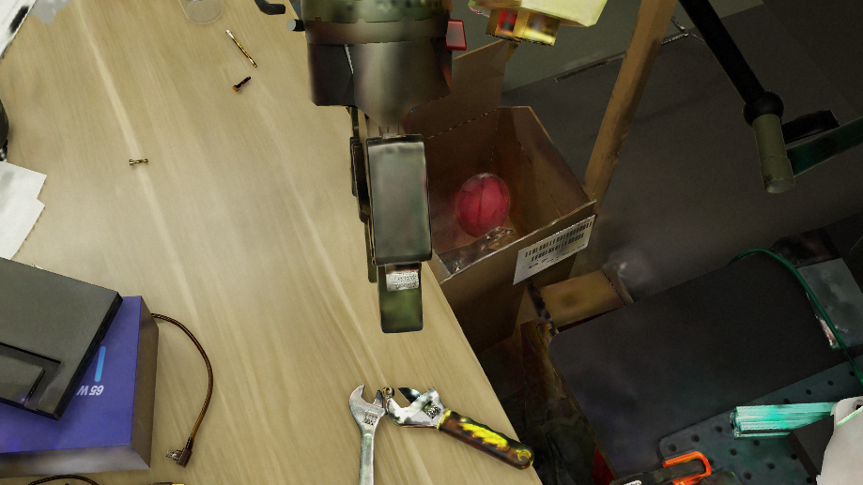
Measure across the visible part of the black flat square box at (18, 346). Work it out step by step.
Physical size ≈ 15.2 cm
Opposite edges: (0, 402), (44, 270)
Size in the image = sqrt((44 - 0)^2 + (402 - 270)^2) = 139 px
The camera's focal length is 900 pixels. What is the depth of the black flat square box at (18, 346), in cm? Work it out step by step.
Distance = focal length * physical size / size in the image = 900 * 15.2 / 139 = 98.4 cm
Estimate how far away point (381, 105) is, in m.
0.43
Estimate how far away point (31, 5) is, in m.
1.29
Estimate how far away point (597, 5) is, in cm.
40.8
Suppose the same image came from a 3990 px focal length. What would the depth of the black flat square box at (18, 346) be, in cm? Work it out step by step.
Distance = focal length * physical size / size in the image = 3990 * 15.2 / 139 = 436.3 cm
